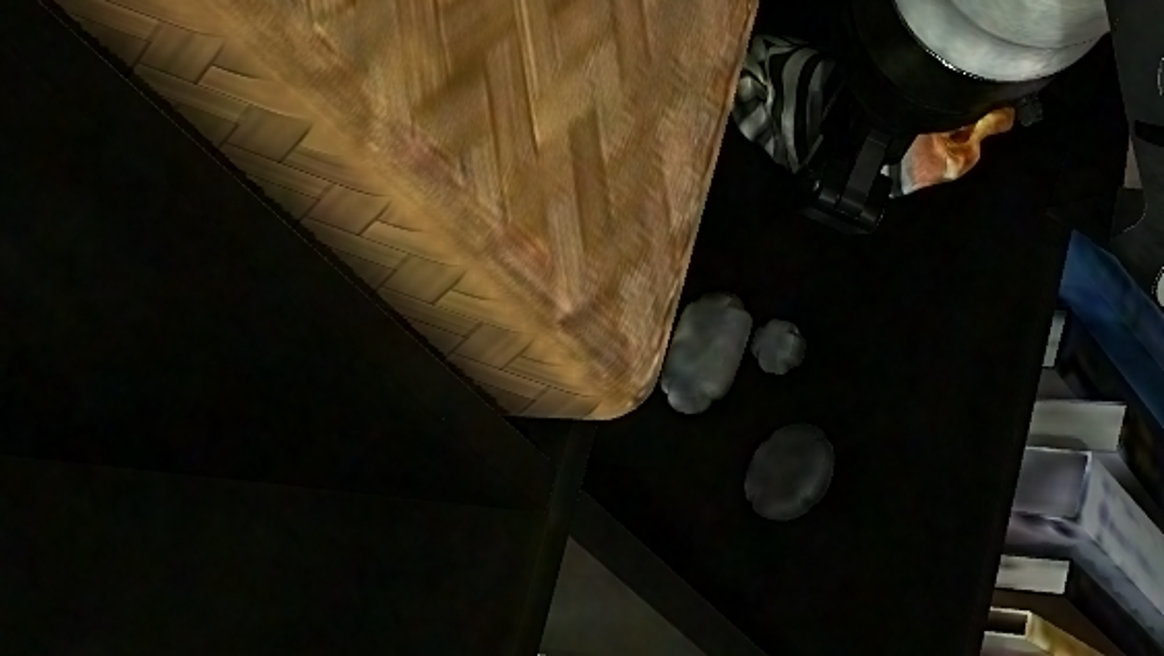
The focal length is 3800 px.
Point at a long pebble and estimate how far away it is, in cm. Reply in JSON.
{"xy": [699, 346], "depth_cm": 157.9}
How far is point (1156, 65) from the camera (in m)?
1.14
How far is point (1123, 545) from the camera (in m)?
1.69
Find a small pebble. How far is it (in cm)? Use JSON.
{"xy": [780, 346], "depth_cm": 156.2}
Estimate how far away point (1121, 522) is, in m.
1.69
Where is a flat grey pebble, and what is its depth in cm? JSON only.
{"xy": [778, 462], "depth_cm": 154.1}
